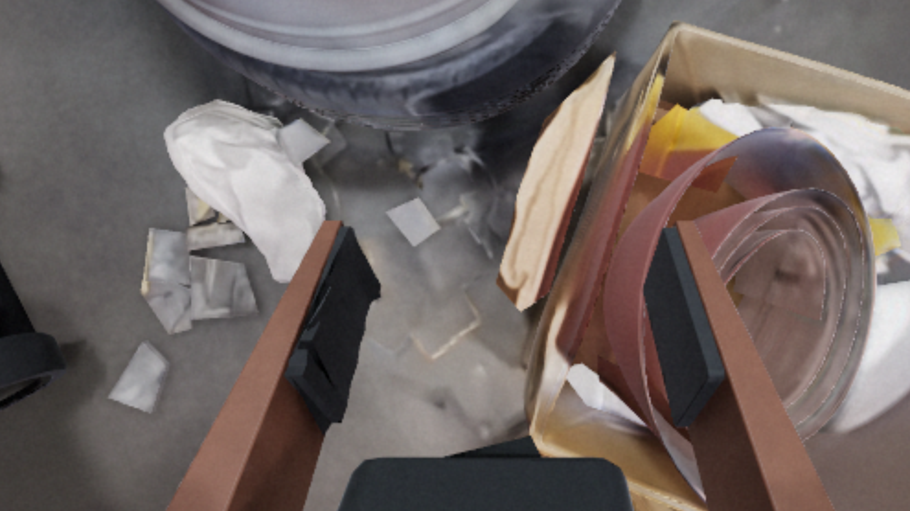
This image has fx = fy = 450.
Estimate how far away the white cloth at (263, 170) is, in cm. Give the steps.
True span ≈ 12.5 cm
Endpoints: (220, 211), (310, 126)
Span in the image = √((310 - 220)² + (211 - 126)²) = 124 px
Distance = focal length · true span / span in the image = 450 · 12.5 / 124 = 45.4 cm
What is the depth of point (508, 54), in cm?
41.7
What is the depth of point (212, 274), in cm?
52.5
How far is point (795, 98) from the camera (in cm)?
39.7
